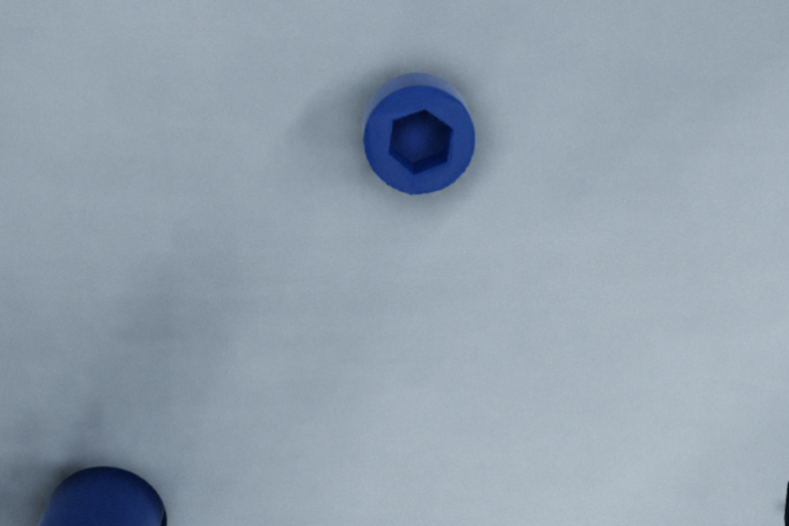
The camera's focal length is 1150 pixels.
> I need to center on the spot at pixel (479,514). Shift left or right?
Right.
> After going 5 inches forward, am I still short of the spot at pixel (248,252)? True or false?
False.
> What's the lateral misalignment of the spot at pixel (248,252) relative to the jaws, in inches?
0.5 inches left.
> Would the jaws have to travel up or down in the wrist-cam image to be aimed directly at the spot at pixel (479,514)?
Down.
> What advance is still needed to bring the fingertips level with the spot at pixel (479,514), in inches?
2.1 inches.
